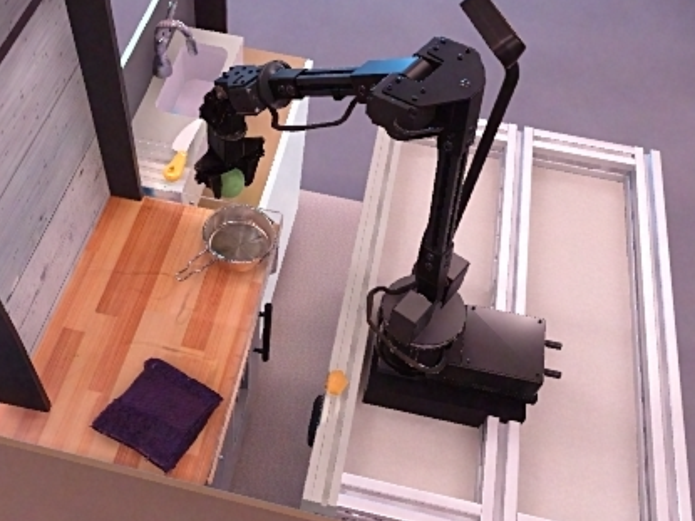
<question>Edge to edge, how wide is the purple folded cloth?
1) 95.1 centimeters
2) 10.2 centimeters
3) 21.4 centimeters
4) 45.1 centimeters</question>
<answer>2</answer>
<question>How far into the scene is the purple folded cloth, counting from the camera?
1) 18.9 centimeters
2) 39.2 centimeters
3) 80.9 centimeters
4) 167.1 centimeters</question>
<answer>3</answer>
